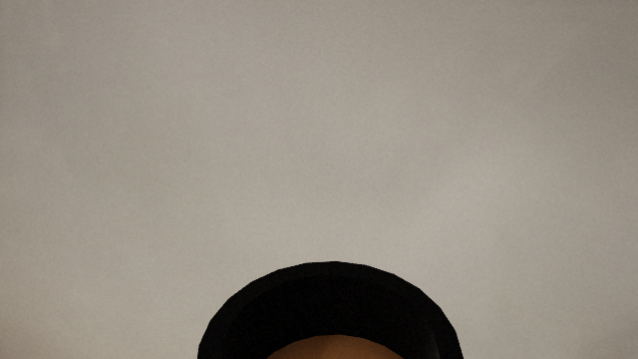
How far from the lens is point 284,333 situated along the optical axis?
0.083 m

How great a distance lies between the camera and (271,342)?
0.271 feet

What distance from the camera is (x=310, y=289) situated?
81 millimetres

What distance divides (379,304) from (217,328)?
0.020 m

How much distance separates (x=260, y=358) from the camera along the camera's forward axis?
0.269 ft

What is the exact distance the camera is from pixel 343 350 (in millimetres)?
83

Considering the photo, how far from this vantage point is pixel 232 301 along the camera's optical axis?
7.7 cm

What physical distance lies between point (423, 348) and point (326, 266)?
0.049 feet

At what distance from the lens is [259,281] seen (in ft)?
0.259

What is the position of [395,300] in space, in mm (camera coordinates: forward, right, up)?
(77, 9, -14)

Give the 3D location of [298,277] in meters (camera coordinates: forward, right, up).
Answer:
(0.079, -0.002, -0.012)

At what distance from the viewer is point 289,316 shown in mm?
82

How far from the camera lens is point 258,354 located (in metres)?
0.081

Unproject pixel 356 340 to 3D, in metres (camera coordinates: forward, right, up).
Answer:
(0.085, 0.005, -0.021)
